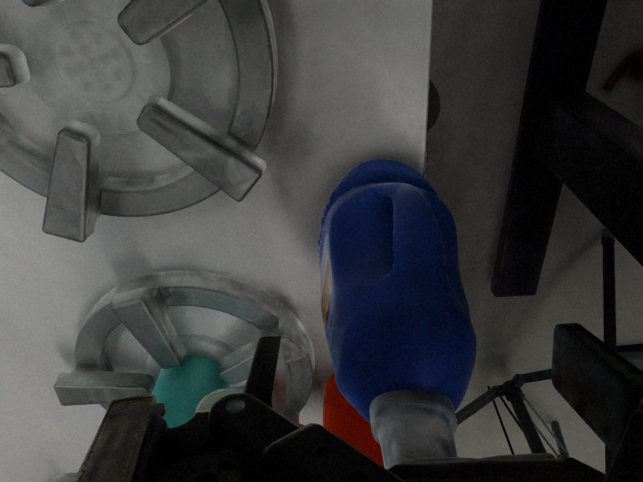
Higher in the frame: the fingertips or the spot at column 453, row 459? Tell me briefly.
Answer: In the frame, the fingertips appear higher than the spot at column 453, row 459.
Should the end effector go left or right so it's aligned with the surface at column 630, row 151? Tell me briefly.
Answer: From what I can see, right.
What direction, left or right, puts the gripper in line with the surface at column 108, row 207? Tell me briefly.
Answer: For the surface at column 108, row 207, it's left.
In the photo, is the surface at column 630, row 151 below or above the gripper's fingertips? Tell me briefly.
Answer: The surface at column 630, row 151 appears above the gripper's fingertips in the photo.
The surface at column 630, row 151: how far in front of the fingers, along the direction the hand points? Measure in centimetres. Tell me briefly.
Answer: 29.1 centimetres from the fingertips.
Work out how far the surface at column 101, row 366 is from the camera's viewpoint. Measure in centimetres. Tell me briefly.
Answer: Maybe 27.0 centimetres.
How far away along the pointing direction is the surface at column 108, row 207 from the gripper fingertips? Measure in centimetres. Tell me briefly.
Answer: 5.2 centimetres along the approach axis.
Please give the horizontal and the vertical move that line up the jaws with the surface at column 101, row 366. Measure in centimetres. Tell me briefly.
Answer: Shift it 15.2 centimetres left and 5.9 centimetres down.
